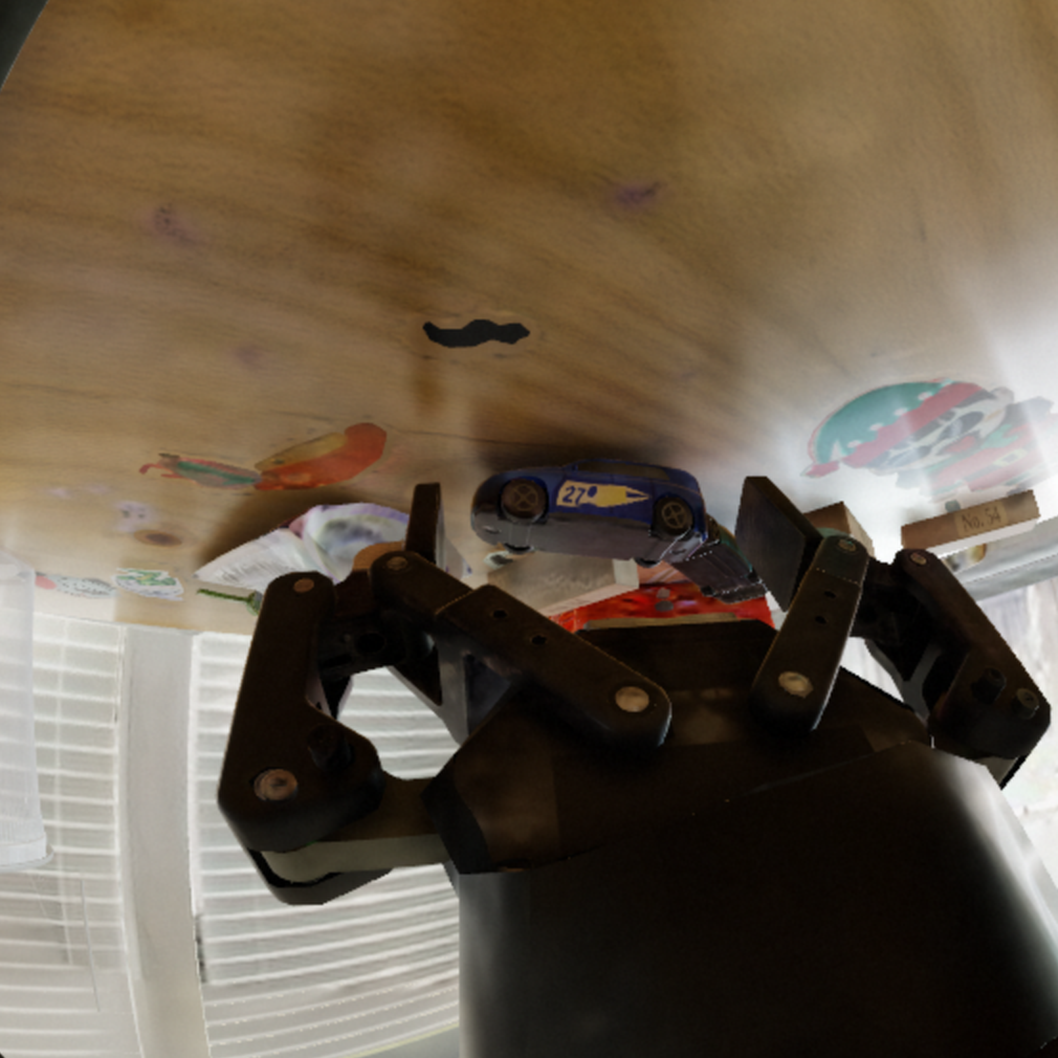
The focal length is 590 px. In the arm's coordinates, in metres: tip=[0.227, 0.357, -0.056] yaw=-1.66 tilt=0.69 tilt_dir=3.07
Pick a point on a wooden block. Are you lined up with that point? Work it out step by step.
Wooden block: at (944, 532)
Going straight down, the gripper lands at: (587, 472)
Offset right in the picture ≈ 0.188 m
Offset up in the picture ≈ -0.050 m
Picture right, in the arm's axes = (cos(yaw), sin(yaw)) = (cos(-1.66), sin(-1.66)) = (-0.089, -0.996)
Picture up, in the arm's axes = (-sin(yaw), cos(yaw)) = (0.996, -0.089)
Move = offset right · picture right + offset up · picture up = 0.188 · (-0.089, -0.996) + (-0.050) · (0.996, -0.089) = (-0.067, -0.183) m
Target = tip + move = (0.227, 0.357) + (-0.067, -0.183) = (0.160, 0.174) m
Length of the move = √((-0.067)² + (-0.183)²) = 0.195 m
Lined up (within 0.02 m)? 0.195 ≥ 0.02, so no
